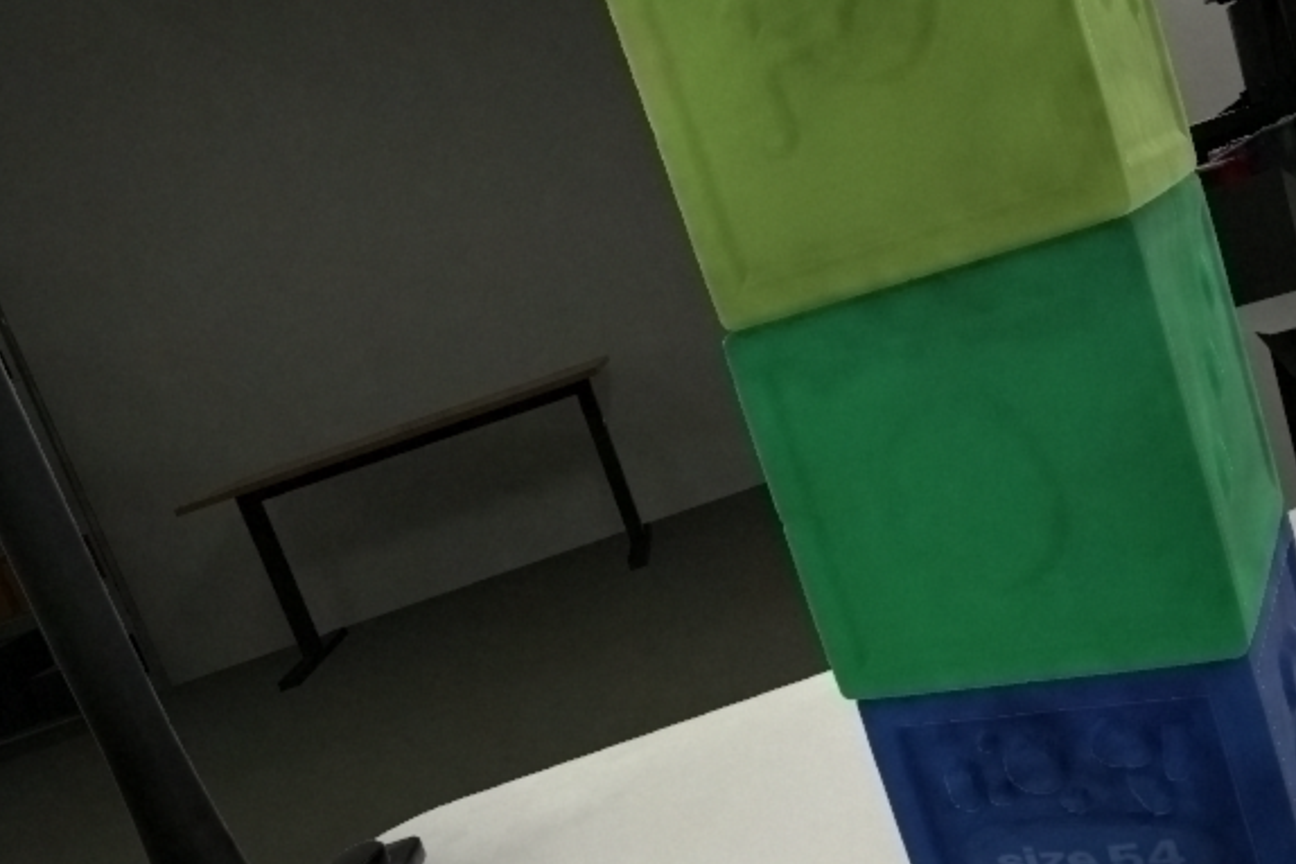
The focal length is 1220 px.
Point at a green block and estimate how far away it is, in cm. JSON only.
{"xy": [1008, 499], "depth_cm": 14.7}
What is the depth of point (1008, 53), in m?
0.13
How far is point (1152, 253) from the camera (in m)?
0.14
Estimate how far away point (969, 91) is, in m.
0.14
